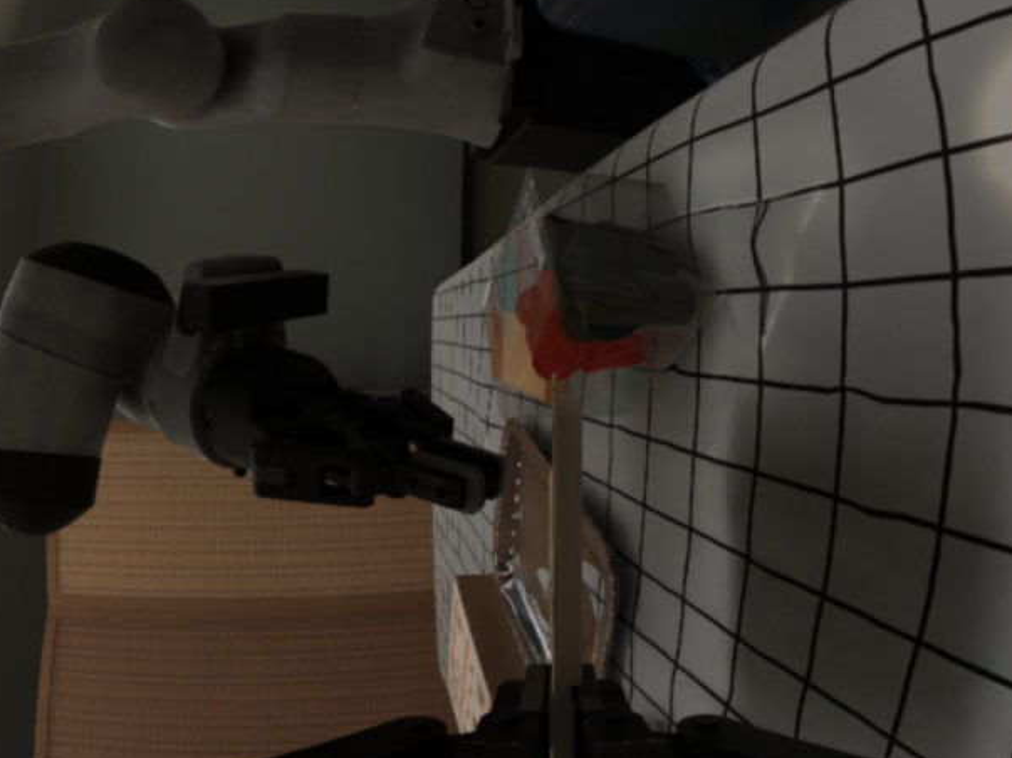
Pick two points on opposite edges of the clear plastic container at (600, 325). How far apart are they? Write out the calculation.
Physical size ≈ 12.9 cm
Edges: (600, 174), (600, 415)
Apparent size = 415 − 174 = 241 px
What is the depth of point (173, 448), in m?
1.414
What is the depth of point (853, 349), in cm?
19.7
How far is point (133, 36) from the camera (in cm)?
36.2
